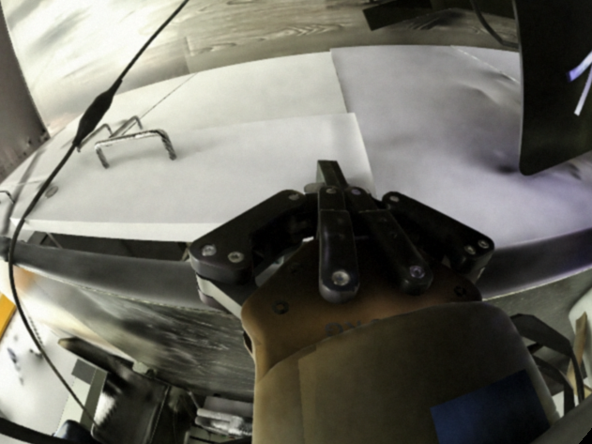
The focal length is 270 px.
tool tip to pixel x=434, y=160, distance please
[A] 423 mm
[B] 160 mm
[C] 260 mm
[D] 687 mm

B

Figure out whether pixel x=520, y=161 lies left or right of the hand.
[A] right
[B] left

A

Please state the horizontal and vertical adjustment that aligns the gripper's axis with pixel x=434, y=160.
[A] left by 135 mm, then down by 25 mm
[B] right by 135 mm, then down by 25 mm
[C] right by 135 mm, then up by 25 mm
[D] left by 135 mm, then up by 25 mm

B

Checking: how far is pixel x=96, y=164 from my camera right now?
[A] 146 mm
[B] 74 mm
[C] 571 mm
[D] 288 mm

D

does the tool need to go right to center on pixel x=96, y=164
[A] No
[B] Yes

A

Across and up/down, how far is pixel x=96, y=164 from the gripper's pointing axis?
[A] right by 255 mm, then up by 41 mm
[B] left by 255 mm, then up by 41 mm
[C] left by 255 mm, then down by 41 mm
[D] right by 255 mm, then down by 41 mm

C

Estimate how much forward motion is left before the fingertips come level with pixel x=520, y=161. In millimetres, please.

19 mm

